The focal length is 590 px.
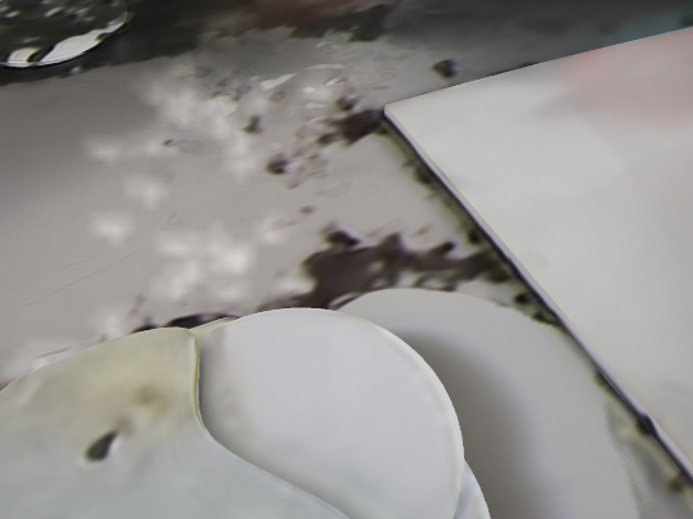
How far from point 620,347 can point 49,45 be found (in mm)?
503

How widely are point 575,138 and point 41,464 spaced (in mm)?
396

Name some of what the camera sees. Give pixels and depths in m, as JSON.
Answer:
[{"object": "mottled disc", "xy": [54, 28], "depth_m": 0.531}]

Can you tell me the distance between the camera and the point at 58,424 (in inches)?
8.87

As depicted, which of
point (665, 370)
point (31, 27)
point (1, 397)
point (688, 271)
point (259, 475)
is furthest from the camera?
point (31, 27)

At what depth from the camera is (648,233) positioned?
377 millimetres

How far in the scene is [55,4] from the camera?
559 millimetres

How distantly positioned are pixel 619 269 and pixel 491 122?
0.15 meters

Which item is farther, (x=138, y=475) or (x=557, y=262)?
(x=557, y=262)

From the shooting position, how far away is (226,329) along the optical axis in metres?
0.27

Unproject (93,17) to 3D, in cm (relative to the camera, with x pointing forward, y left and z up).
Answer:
(54.6, 23.0, 22.0)

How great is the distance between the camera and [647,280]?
1.151 feet

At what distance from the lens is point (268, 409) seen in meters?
0.24

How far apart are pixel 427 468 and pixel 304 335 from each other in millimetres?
79

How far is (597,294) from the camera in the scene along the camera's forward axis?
342mm

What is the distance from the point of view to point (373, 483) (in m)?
0.22

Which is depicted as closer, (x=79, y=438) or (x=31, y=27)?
(x=79, y=438)

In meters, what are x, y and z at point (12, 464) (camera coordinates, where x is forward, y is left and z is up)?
(0.216, 0.121, -0.075)
